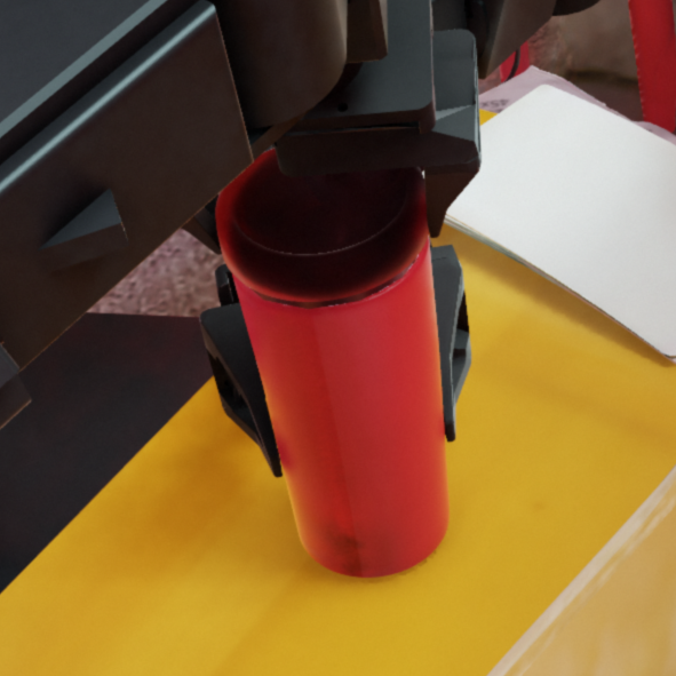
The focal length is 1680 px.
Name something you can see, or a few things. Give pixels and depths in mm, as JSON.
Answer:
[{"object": "flat white rectangle", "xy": [665, 223], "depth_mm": 895}]

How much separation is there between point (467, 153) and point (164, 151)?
0.159m

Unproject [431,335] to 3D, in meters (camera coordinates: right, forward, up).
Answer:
(0.039, 0.693, 0.001)

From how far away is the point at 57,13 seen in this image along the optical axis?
44.4 centimetres

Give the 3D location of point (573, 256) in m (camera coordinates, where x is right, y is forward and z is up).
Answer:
(0.123, 0.883, 0.042)

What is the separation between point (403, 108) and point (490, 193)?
357 millimetres

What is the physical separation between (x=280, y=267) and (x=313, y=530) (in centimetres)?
16.5

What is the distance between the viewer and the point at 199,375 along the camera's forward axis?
4.359 ft

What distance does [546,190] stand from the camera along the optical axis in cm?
92.3

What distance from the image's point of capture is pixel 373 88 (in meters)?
0.583

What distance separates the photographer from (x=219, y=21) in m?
0.471

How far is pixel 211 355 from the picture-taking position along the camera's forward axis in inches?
30.74

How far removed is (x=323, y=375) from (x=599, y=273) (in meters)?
0.249

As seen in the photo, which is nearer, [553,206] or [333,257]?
[333,257]

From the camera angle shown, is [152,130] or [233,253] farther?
[233,253]

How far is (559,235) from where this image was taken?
89.6 cm

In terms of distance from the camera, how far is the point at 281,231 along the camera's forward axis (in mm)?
656
